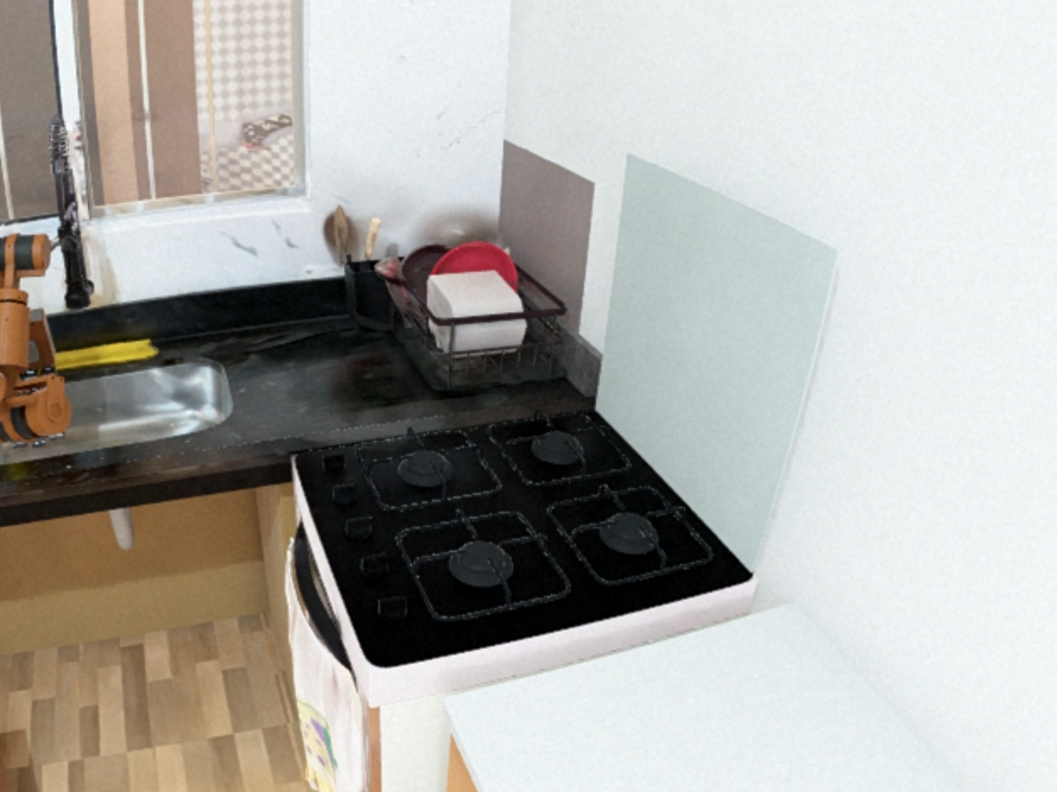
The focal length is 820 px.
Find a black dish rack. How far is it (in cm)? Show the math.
Position in the image: (419, 345)
Edges: (355, 326), (555, 326)
Size in pixels = 555 - 355 = 200 px
Physical size: about 43.9 cm
Distance = focal length * physical size / size in pixels = 820 * 43.9 / 200 = 180.0 cm
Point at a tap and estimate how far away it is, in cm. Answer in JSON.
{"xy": [78, 271], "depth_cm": 146.1}
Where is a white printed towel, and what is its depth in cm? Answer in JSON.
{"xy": [325, 770], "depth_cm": 137.1}
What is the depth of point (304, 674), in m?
1.255
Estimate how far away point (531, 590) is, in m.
1.113
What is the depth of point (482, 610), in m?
1.077
